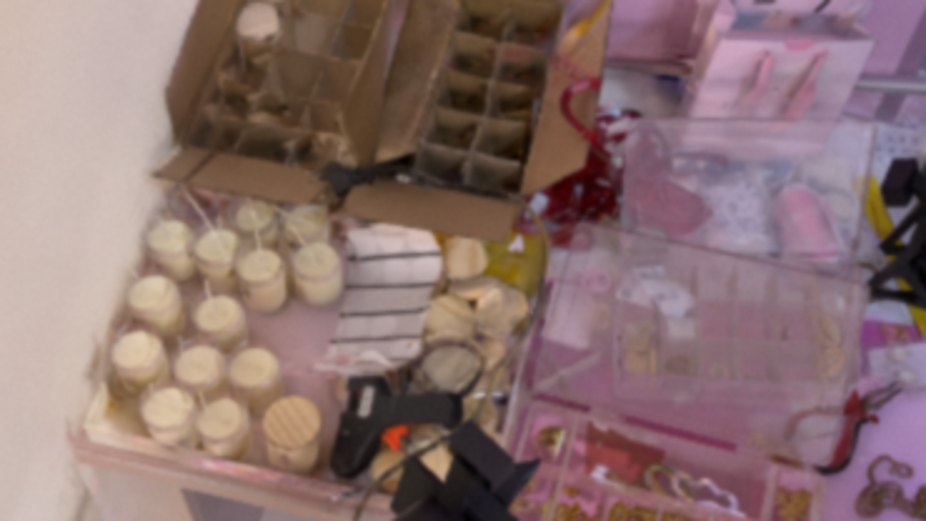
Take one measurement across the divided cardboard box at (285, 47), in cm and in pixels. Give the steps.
Physical size: about 20.4 cm
Endpoints: (188, 29), (387, 67)
Size in the image = sqrt((387 - 188)^2 + (67 - 29)^2) = 203 px
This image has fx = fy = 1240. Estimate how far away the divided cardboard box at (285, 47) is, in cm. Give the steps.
Distance = focal length * physical size / size in the image = 1240 * 20.4 / 203 = 124.6 cm
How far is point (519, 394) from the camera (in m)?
1.23
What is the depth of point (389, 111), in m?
1.27
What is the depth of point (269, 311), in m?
1.27
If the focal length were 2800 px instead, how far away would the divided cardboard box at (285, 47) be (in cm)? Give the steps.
Distance = focal length * physical size / size in the image = 2800 * 20.4 / 203 = 281.4 cm
